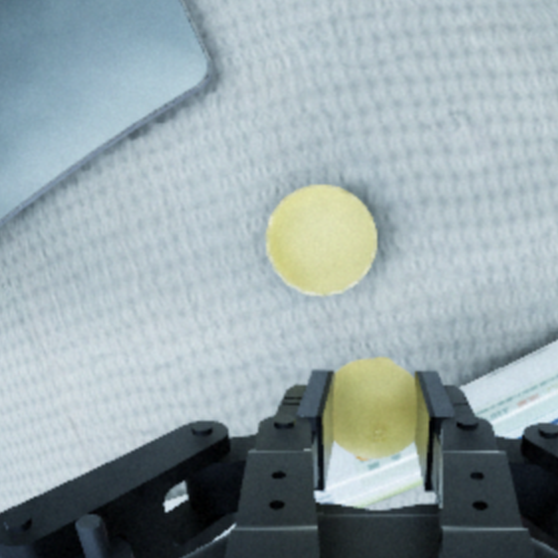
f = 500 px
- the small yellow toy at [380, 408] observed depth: 135 mm
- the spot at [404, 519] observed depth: 74 mm
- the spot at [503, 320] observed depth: 218 mm
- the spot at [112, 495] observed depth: 82 mm
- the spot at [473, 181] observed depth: 209 mm
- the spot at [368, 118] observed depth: 213 mm
